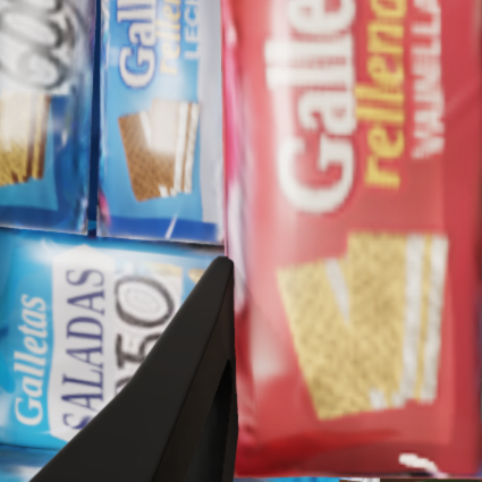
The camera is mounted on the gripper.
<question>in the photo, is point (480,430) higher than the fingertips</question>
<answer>No</answer>
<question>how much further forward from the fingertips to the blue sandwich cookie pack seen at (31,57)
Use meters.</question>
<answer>0.124 meters</answer>
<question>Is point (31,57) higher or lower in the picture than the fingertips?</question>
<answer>Higher</answer>
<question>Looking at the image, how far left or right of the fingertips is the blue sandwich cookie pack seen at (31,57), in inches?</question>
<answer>Left 3.7 inches</answer>
